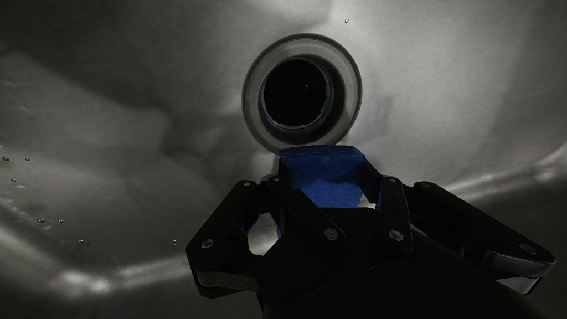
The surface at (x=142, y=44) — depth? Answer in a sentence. Its depth is about 141 mm.
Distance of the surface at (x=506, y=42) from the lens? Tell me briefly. About 169 mm.
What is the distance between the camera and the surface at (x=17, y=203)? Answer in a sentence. It's about 193 mm away.
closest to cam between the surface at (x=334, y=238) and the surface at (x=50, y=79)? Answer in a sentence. The surface at (x=334, y=238) is in front.
